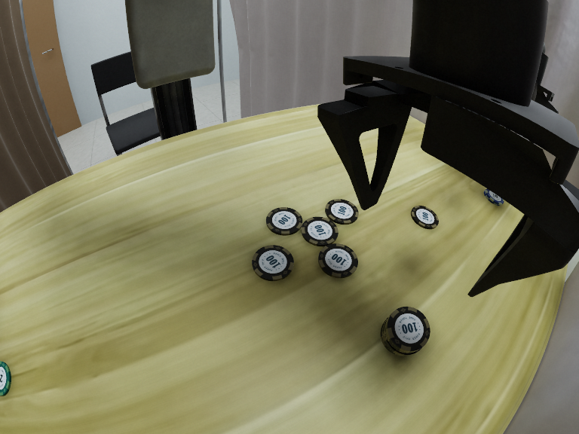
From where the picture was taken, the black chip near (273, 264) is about 24.0 cm away.
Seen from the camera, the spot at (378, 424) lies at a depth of 14.1 cm.
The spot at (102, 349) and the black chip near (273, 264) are 18.3 cm apart.
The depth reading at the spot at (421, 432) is 13.1 cm.
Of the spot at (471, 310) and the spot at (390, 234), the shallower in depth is the spot at (471, 310).
